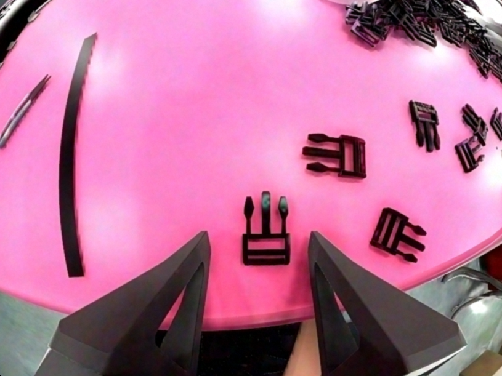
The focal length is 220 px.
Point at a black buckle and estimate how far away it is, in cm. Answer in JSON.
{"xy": [265, 226], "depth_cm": 10.3}
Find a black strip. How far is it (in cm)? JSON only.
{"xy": [75, 94], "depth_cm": 12.3}
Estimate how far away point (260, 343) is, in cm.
28.7
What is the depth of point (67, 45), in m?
0.141
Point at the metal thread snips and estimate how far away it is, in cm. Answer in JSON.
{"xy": [23, 105], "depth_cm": 12.3}
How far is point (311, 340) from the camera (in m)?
0.242
